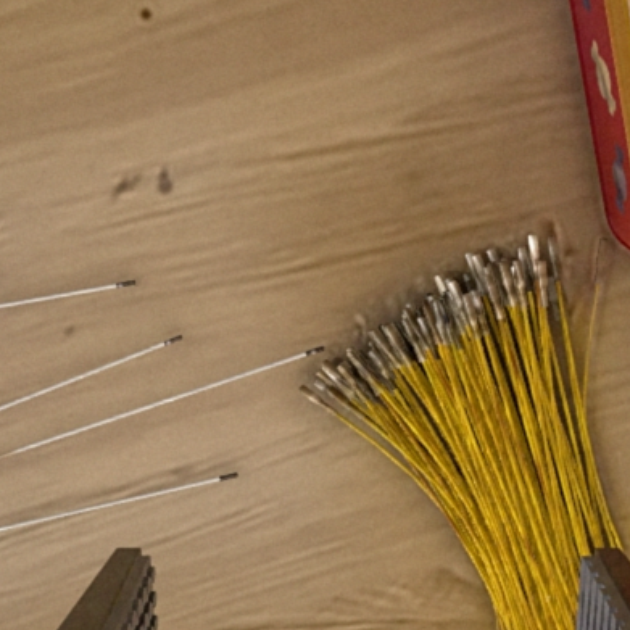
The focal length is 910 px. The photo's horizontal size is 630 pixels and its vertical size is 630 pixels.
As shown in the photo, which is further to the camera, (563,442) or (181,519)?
(181,519)

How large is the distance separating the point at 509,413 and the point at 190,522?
4.29 inches

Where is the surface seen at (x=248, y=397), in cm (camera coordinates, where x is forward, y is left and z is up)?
(28.4, 2.0, -2.6)

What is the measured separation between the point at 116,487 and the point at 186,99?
0.405 feet

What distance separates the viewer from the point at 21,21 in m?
0.265

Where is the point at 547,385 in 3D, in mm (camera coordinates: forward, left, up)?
(273, -70, -22)

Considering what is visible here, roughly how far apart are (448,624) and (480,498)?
0.055 m

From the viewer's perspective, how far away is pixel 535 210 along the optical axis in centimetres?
26.6

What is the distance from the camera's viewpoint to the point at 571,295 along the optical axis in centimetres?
27.1

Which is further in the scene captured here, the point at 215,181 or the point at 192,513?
the point at 192,513

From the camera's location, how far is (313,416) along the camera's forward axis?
28.4cm

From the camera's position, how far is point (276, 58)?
26.3 cm

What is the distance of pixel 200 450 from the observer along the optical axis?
0.289m

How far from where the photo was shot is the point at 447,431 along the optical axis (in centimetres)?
27.0

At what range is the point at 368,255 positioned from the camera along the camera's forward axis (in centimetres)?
27.2

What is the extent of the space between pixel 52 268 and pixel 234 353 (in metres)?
0.060

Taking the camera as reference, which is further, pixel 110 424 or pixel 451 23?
pixel 110 424

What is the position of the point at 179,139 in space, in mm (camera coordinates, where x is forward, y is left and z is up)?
(269, 39, 51)

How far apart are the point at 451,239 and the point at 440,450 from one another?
0.064 m

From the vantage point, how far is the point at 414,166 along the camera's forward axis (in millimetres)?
266
